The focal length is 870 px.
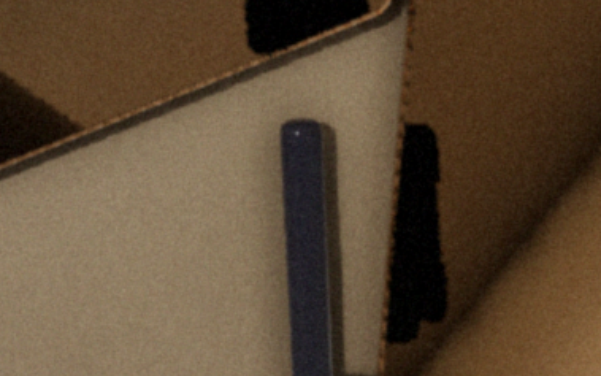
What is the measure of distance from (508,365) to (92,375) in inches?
2.96

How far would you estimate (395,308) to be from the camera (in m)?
0.153

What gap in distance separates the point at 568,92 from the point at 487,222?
2.6cm

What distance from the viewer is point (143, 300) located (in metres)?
0.157

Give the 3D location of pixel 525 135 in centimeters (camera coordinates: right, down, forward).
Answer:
(3.8, -0.9, 14.6)

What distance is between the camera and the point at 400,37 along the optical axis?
14.7 centimetres

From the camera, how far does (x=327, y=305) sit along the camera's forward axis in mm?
153

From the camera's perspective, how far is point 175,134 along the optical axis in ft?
0.493

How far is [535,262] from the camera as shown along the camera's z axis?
0.497ft

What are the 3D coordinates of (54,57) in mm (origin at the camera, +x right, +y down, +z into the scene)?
(-40, -21, 141)

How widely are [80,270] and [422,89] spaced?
0.068m

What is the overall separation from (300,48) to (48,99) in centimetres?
4.3

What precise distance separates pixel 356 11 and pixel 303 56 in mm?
12

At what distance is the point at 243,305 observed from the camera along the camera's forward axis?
158 millimetres

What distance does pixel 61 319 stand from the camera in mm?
158

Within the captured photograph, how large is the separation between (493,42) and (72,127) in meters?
0.071

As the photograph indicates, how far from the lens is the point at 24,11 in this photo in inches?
5.49

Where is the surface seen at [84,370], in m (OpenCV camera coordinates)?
(-0.040, 0.033, 0.160)
